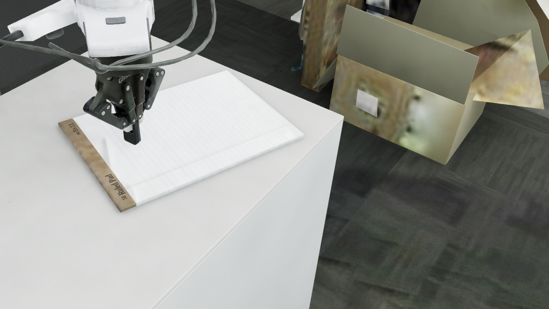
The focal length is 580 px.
(1) Compute the depth of the white notepad near (178, 125) in camera coordinates. I need it in inches. Digits only.
Solution: 34.5
(2) What distance separates the spot at (212, 160) from the white notepad near (178, 125), in inches? Digits only.
Solution: 3.8
(3) Is the spot at (89, 78) less than 90 inches away from where the picture was taken? True or false?
Solution: True
(4) how far between the spot at (96, 305) and the spot at (543, 228)
I need it in inches. Digits only.
Solution: 81.1
(5) If I'm looking through this camera, how far away is the spot at (75, 272), in inches? Digits only.
Solution: 26.1
(6) dist the spot at (296, 156) to the spot at (75, 272), in inches? Digits only.
Solution: 13.7
(7) In this picture, how far from the camera is the spot at (96, 305), in inches? Digits only.
Solution: 24.9
(8) For the log: distance between the spot at (183, 217) and the spot at (89, 78), in inches? Digits only.
Solution: 14.4
